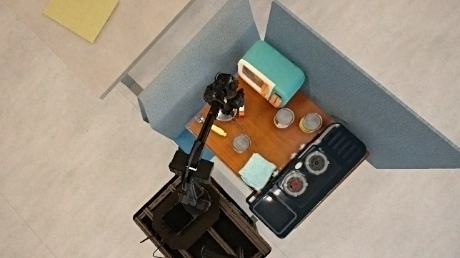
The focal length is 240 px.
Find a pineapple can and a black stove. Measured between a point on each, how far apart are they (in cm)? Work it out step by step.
Pineapple can: at (310, 122), depth ≈ 87.9 cm
Black stove: at (281, 202), depth ≈ 87.9 cm
Offset in the image plane ≈ 31.3 cm
Depth offset = 87.9 - 87.9 = 0.0 cm
Total distance = √(offset in the image plane² + depth offset²) = √(31.3² + 0.0²) = 31.3 cm
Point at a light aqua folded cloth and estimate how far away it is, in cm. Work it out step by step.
Location: (254, 175)
Opposite edges: (247, 184), (265, 159)
Size in the image = √((265 - 247)² + (184 - 159)²) = 31 px
Real size ≈ 11.9 cm
Depth = focal length · real size / size in the image = 240 · 11.9 / 31 = 92.1 cm
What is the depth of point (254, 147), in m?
0.943
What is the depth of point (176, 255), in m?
0.994
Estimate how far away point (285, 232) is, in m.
0.873
